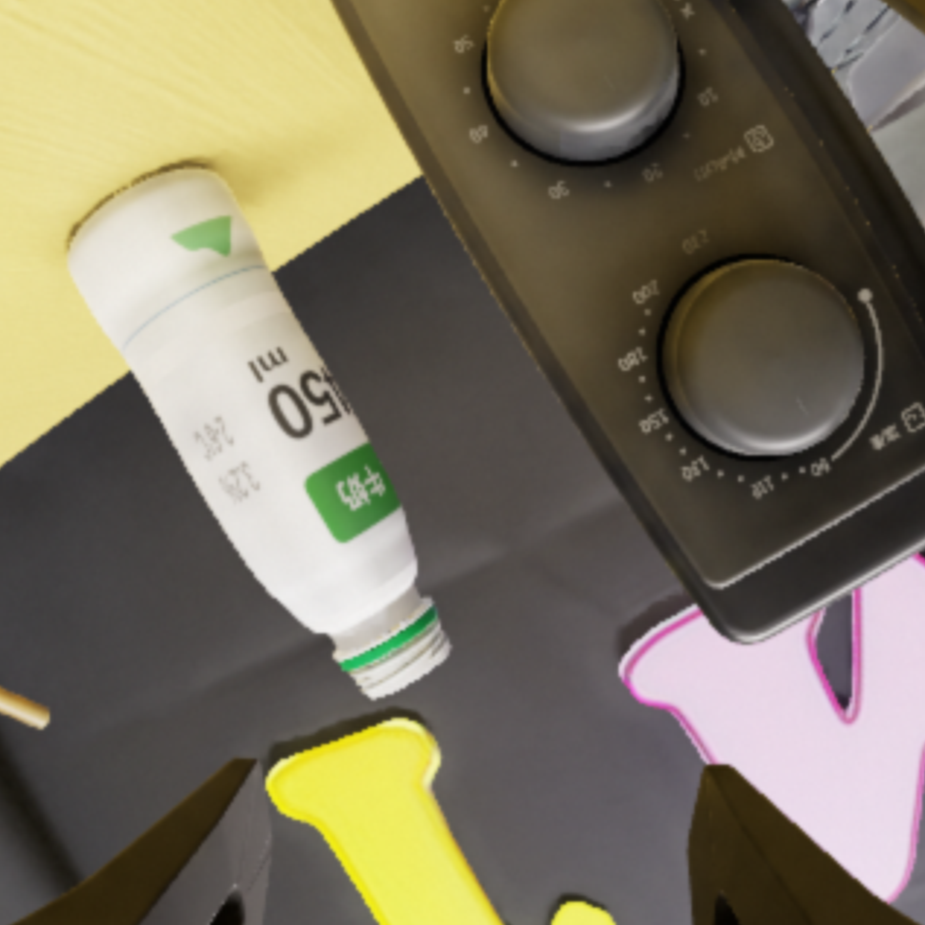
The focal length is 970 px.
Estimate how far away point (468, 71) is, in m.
0.176
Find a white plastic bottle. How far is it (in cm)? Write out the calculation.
Position in the image: (278, 488)
Opposite edges: (126, 190), (408, 683)
Size in pixels = sqrt((408 - 126)**2 + (683 - 190)**2) = 568 px
True size ~ 19.3 cm
Distance from the camera = focal length * true size / size in pixels = 970 * 19.3 / 568 = 33.0 cm
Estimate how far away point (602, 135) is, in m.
0.160
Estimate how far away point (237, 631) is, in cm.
77.5
